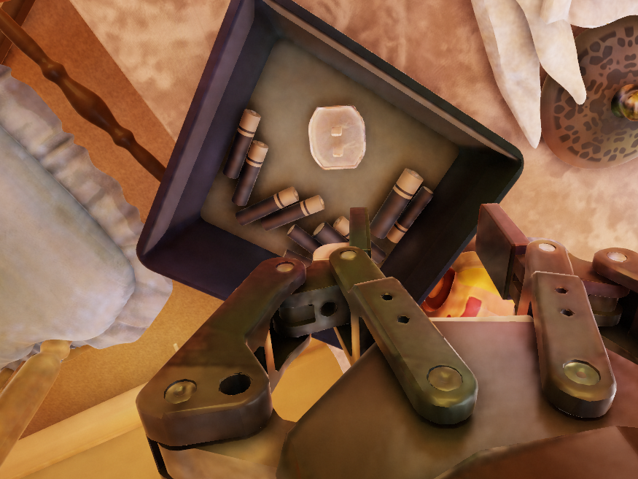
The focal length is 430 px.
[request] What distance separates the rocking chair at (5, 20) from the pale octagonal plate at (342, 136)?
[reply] 52.8 cm
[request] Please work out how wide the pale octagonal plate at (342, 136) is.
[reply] 3.5 cm
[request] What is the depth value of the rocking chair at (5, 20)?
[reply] 51.5 cm
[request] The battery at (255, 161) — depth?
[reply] 26.7 cm
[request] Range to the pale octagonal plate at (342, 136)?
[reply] 27.0 cm
